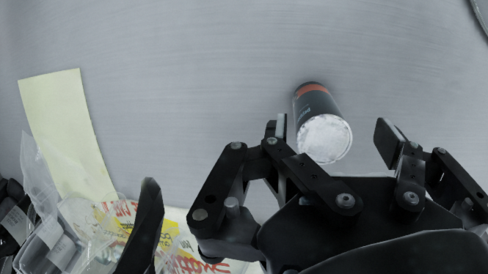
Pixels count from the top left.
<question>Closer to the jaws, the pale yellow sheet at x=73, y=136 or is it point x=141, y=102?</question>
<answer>Point x=141, y=102</answer>
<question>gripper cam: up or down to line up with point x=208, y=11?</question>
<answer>Up</answer>
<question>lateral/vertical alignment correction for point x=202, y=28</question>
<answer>Left: 11.7 centimetres, then up: 6.7 centimetres</answer>
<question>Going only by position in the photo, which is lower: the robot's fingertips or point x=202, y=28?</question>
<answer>The robot's fingertips</answer>
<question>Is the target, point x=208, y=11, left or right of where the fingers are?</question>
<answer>Left</answer>
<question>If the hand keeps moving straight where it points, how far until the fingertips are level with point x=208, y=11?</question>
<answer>Approximately 7.1 centimetres</answer>
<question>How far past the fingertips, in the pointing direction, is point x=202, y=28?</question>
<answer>Approximately 7.0 centimetres</answer>
